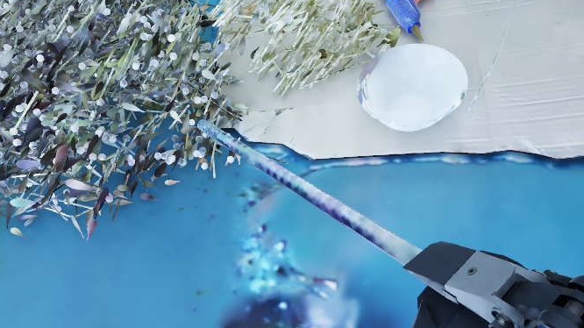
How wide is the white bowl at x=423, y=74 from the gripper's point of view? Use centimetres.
11.6 centimeters

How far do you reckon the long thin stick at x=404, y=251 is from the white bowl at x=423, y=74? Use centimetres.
39.8 centimeters

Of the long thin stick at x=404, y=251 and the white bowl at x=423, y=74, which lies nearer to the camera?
the long thin stick

